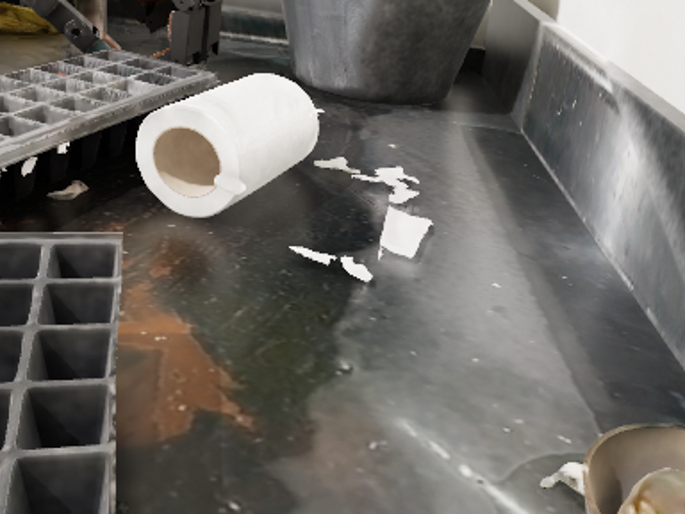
So how far away from us is the white paper roll at pixel (272, 127) in this picture? Close to 445 millimetres.
Check: the surface at (234, 100) nearer than 200 millimetres to camera? No.
Checking: how far is the torn white paper scrap at pixel (409, 238) from the white paper roll at pixel (272, 127)? 100 millimetres or so.
What depth does the camera see the torn white paper scrap at pixel (409, 238) at? The torn white paper scrap at pixel (409, 238) sits about 438 millimetres away.
Estimate how far from the lens the surface at (148, 489) is. Around 251 millimetres.
